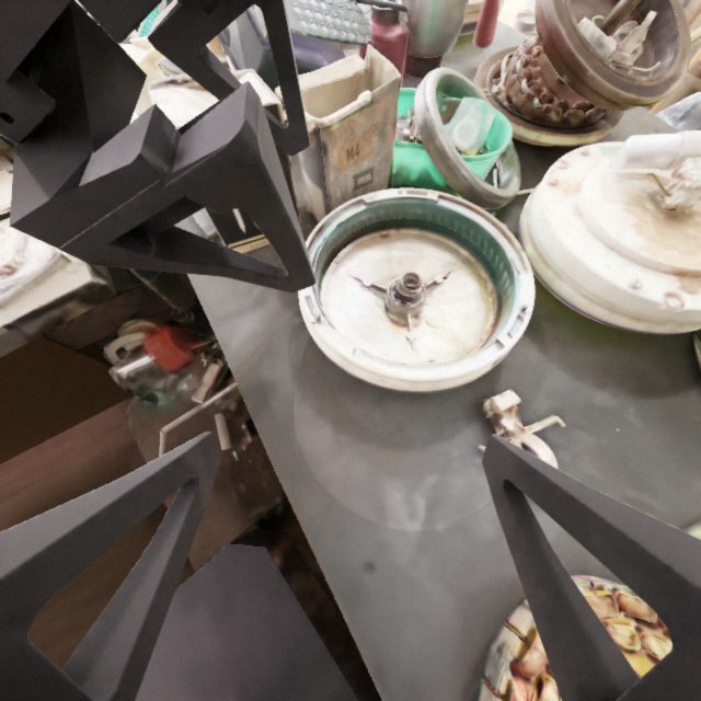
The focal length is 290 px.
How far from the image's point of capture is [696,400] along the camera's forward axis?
0.253 metres

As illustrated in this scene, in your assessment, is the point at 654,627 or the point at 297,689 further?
the point at 297,689

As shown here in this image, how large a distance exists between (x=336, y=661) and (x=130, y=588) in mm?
772

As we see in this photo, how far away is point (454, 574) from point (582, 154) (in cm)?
39.1

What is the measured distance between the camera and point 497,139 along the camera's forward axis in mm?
323

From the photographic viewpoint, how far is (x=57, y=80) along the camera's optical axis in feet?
0.257

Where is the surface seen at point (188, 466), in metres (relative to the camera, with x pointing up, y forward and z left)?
(-0.036, 0.089, 0.050)

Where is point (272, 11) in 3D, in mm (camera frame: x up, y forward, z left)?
(148, 126, 34)

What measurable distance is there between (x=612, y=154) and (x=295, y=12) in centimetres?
34.1

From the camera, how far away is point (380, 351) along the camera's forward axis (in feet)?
0.856

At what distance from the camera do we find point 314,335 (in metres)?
0.240

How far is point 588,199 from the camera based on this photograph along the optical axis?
249 millimetres

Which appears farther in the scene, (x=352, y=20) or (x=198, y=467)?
(x=352, y=20)

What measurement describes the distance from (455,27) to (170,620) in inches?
46.06

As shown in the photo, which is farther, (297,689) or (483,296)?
(297,689)

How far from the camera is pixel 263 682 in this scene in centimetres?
57.6

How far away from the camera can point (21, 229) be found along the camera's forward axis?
0.074 meters
